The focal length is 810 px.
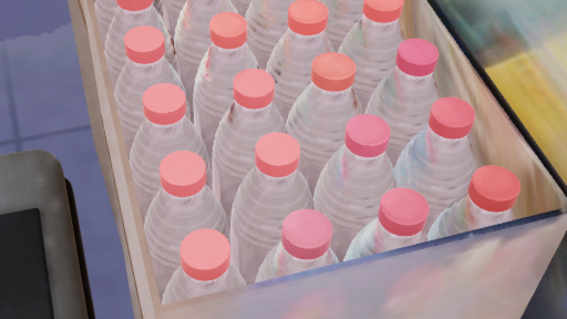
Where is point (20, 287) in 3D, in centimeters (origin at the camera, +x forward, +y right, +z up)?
(103.5, -33.5, -16.3)

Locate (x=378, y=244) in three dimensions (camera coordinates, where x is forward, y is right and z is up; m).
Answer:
(0.521, 0.061, -0.054)

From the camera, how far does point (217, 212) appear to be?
21.64 inches

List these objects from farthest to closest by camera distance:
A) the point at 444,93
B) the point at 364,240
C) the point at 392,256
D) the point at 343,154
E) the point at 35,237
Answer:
the point at 35,237 > the point at 444,93 > the point at 343,154 > the point at 364,240 > the point at 392,256

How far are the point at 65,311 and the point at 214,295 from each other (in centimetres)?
63.2

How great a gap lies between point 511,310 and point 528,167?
4.54 inches

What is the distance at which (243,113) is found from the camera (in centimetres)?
58.3

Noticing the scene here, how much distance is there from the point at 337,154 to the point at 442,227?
0.292ft

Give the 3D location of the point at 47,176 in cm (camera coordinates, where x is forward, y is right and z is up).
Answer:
(117.2, -34.1, -2.5)

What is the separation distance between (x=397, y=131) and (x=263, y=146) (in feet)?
0.463

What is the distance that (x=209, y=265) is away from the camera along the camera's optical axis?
47.2 cm

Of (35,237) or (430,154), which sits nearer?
(430,154)

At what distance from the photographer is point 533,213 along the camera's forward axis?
0.551 meters

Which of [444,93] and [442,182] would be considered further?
[444,93]

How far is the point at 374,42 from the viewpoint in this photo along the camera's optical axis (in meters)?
0.657

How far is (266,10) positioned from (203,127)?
113 mm

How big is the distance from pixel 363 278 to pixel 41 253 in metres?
0.692

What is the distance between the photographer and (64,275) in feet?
3.498

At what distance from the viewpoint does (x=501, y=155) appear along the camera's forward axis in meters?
0.575

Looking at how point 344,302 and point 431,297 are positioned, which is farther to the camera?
point 431,297

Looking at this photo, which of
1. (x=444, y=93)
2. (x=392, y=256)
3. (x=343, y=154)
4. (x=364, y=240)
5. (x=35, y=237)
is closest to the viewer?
(x=392, y=256)

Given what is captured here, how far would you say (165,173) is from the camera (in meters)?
0.516

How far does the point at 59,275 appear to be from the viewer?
106.2 centimetres
